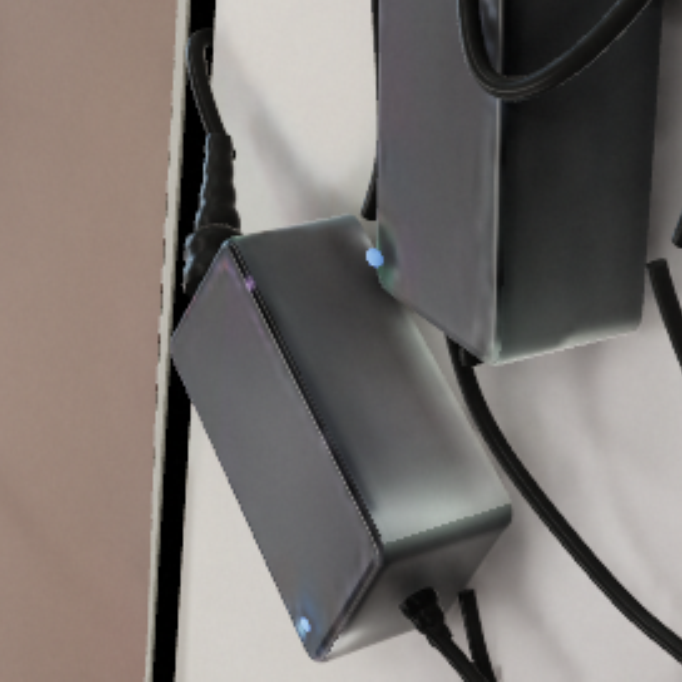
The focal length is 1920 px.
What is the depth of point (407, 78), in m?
0.34
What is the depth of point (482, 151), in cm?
32.3
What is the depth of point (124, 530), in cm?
53.7
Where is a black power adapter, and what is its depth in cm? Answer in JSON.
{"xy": [297, 367], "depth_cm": 38.8}
